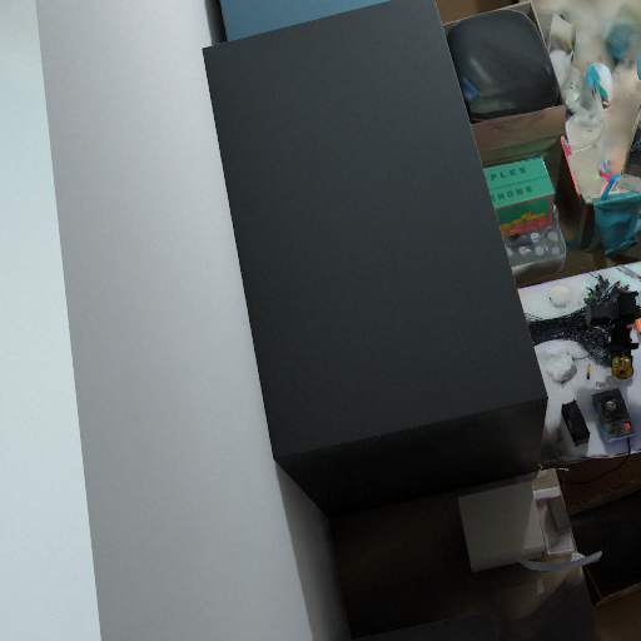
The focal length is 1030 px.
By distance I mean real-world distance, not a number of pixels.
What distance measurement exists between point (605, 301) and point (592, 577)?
920mm

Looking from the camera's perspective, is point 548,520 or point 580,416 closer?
point 548,520

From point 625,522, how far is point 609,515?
0.188 ft

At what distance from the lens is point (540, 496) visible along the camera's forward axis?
288.1 centimetres

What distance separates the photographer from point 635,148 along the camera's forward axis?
348.1 centimetres

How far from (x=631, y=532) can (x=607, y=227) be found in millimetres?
1049

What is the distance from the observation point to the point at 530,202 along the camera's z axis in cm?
361.9

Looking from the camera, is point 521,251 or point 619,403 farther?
point 521,251

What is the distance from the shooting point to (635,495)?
11.479ft

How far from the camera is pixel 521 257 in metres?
3.794

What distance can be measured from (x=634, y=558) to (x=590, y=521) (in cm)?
18.2

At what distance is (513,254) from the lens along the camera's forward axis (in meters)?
3.796

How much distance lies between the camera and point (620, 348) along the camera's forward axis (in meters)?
3.086

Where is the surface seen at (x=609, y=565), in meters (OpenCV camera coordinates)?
(0.952, 0.807, 3.413)

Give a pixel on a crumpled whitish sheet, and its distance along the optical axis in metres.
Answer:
[556, 366], 3.307 metres

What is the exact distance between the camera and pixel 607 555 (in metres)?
3.422

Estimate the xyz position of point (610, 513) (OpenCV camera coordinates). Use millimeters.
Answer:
(974, 650, 3479)

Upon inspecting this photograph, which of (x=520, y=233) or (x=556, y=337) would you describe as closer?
(x=556, y=337)
